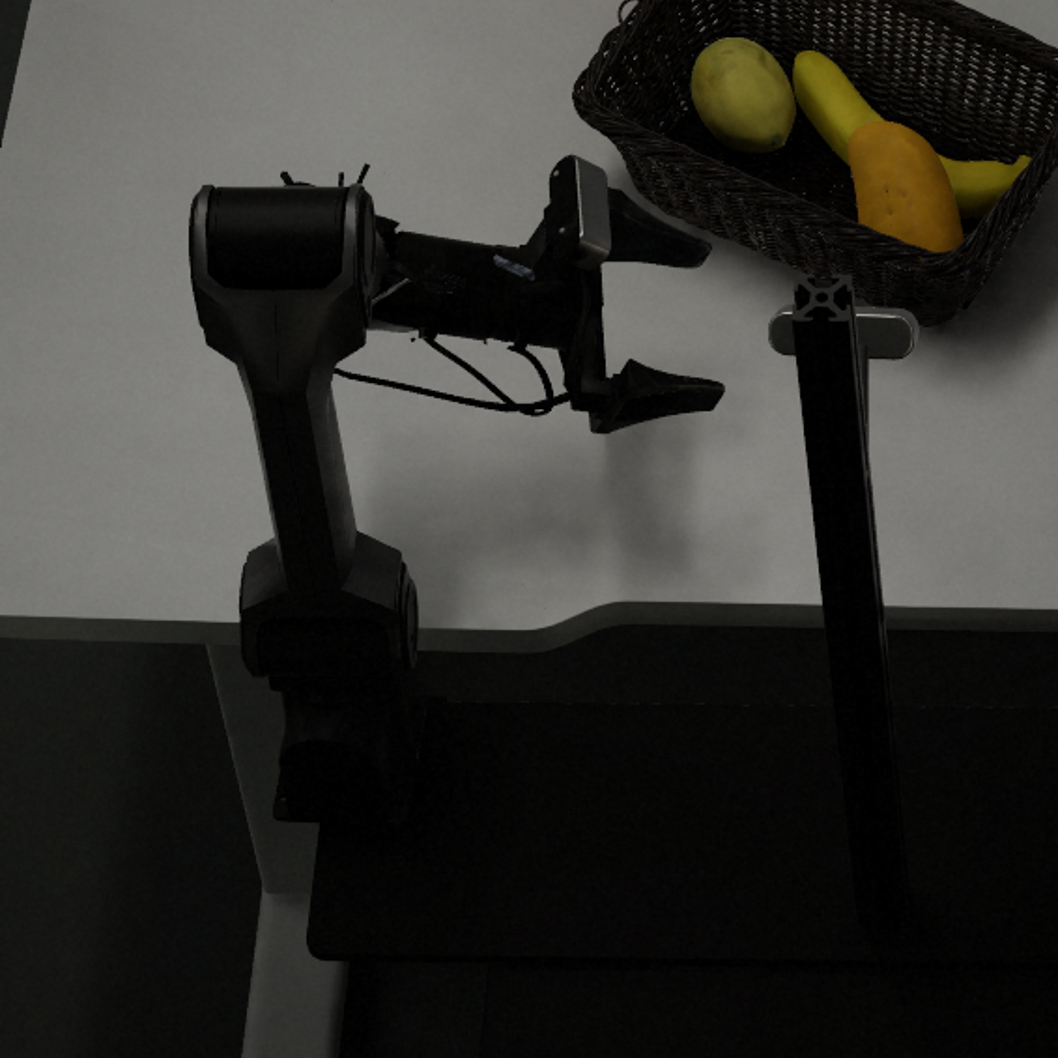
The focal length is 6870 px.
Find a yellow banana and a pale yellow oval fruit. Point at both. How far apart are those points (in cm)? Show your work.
Yellow banana: at (825, 105), depth ~ 434.0 cm
Pale yellow oval fruit: at (729, 94), depth ~ 432.0 cm
Gap in the image plane ~ 6.0 cm
Depth gap = 434.0 - 432.0 = 2.0 cm
Straight-line distance = sqrt(gap in the image plane**2 + depth gap**2) = sqrt(6.0**2 + 2.0**2) = 6.3 cm
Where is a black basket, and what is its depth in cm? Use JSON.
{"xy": [819, 232], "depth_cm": 421.7}
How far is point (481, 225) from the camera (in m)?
4.348
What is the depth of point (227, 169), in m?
4.385
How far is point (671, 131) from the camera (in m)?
4.379
